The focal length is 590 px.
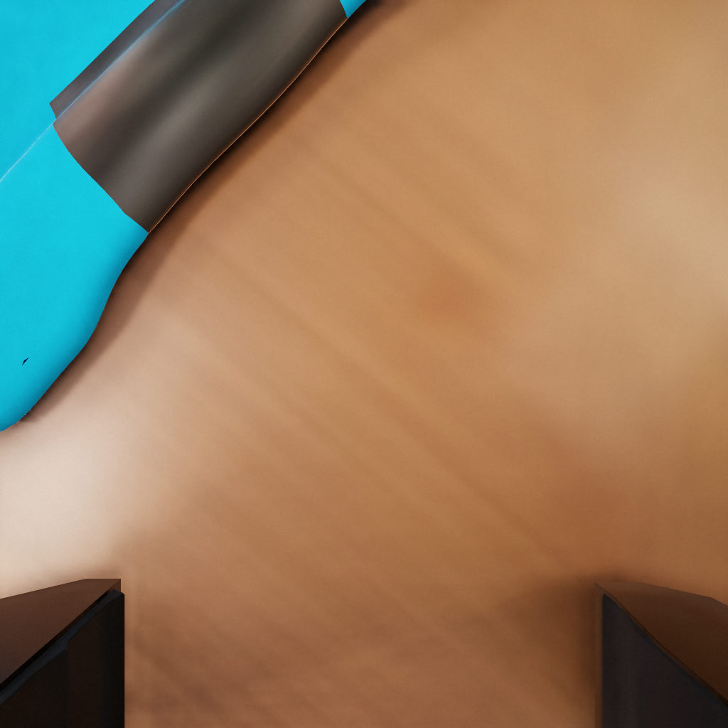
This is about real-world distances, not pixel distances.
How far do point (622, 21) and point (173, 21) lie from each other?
5.4cm

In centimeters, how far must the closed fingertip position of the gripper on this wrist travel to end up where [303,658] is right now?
0.8

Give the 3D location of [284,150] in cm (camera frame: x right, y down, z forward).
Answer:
(-1.0, -2.7, 7.4)

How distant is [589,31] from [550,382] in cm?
4.4

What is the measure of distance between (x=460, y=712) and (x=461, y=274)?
5.4 centimetres

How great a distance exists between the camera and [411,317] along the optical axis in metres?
0.074

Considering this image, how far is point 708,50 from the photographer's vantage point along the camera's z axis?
0.241 feet

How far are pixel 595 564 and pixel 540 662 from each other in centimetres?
1.4

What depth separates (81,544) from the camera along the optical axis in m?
0.074

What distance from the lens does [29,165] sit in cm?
6.7

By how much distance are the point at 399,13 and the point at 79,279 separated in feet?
0.165

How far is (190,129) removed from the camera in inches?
2.62

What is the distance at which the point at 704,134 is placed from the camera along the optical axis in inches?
2.89

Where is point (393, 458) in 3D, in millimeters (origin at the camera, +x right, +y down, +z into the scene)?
(4, 12, 73)

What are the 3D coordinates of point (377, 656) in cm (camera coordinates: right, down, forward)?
(0.2, 3.6, 7.3)

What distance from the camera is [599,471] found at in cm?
7.3

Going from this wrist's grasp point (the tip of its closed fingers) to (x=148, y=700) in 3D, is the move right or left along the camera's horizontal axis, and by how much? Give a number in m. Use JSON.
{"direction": "left", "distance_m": 0.026}

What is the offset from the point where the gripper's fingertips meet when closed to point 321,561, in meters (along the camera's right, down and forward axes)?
(-0.004, -0.011, 0.005)

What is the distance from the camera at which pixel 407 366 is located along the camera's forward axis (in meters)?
0.074

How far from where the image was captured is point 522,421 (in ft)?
0.241
